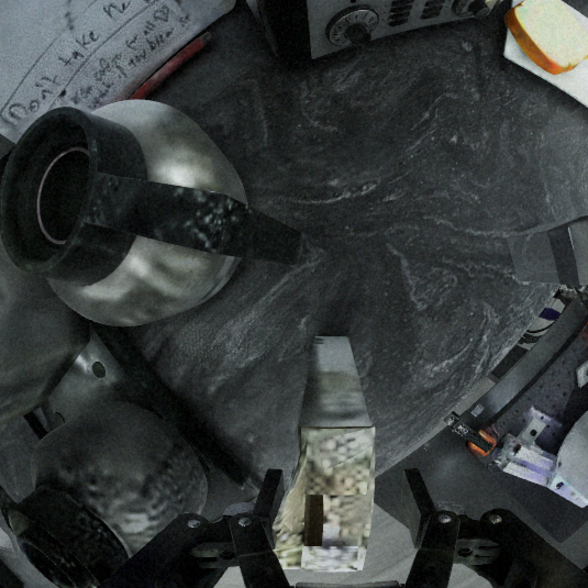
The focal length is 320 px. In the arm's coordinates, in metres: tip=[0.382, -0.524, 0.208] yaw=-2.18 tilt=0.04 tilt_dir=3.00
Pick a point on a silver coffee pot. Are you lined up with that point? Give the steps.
Silver coffee pot: pixel (133, 250)
Spot straight below the gripper: (337, 385)
Error right in the image ≈ -0.113 m
Error up in the image ≈ 0.114 m
Image right, in the arm's axes = (cos(yaw), sin(yaw)) = (cos(-2.18), sin(-2.18)) = (-0.572, -0.820)
Image up, in the arm's axes = (-sin(yaw), cos(yaw)) = (0.820, -0.572)
Move = error right × image right + error up × image up = -0.113 × (-0.572, -0.820) + 0.114 × (0.820, -0.572) = (0.158, 0.027) m
New position = tip + move = (0.382, -0.524) + (0.158, 0.027) = (0.540, -0.497) m
Distance to move = √(0.158² + 0.027²) = 0.160 m
Lined up (within 0.02 m)? 0.160 ≥ 0.02, so no
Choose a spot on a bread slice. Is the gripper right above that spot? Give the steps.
Bread slice: pixel (546, 48)
Spot straight below the gripper: (337, 385)
Error right in the image ≈ 0.236 m
Error up in the image ≈ 0.347 m
Image right, in the arm's axes = (cos(yaw), sin(yaw)) = (cos(-2.18), sin(-2.18)) = (-0.572, -0.820)
Image up, in the arm's axes = (-sin(yaw), cos(yaw)) = (0.820, -0.572)
Move = error right × image right + error up × image up = 0.236 × (-0.572, -0.820) + 0.347 × (0.820, -0.572) = (0.150, -0.392) m
New position = tip + move = (0.382, -0.524) + (0.150, -0.392) = (0.532, -0.916) m
Distance to move = √(0.150² + (-0.392)²) = 0.420 m
Lined up (within 0.02 m)? 0.420 ≥ 0.02, so no
